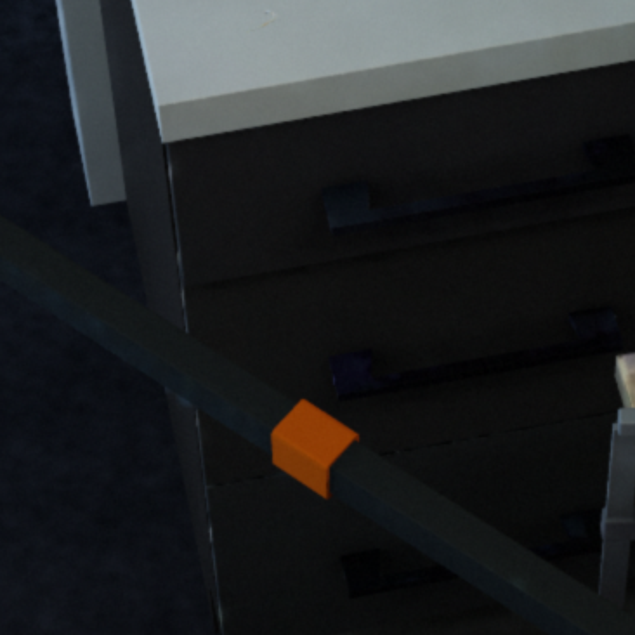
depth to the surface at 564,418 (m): 2.54
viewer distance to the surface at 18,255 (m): 1.68
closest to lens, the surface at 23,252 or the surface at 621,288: surface at 23,252
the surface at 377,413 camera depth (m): 2.49
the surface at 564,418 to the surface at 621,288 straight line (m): 0.17
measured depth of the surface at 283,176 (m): 2.20
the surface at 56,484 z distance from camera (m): 2.97
